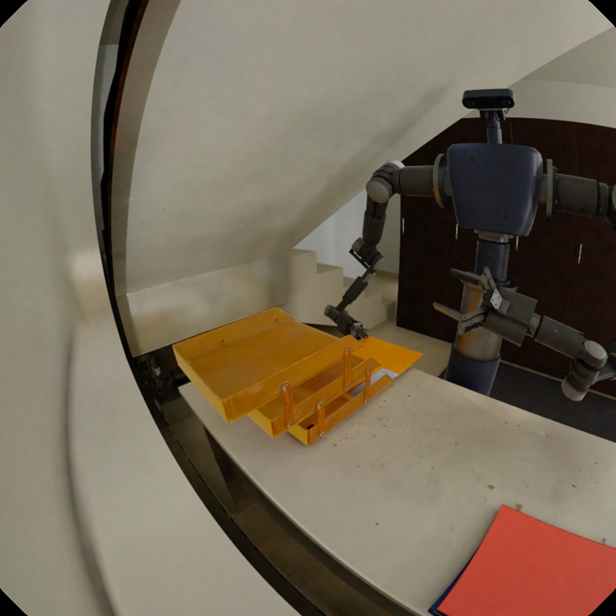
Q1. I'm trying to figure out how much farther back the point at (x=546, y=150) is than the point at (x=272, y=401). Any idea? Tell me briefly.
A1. Estimated 0.72 m.

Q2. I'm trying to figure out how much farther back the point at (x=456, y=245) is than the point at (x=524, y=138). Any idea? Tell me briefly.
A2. Estimated 0.72 m.

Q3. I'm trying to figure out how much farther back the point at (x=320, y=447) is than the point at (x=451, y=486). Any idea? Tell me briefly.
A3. Estimated 0.15 m.

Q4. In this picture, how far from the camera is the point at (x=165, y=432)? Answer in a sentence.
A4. The camera is 1.53 m from the point at (x=165, y=432).

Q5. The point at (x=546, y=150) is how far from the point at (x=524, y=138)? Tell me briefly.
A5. approx 0.19 m

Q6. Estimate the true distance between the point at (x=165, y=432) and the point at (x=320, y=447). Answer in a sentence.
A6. They're about 1.39 m apart.

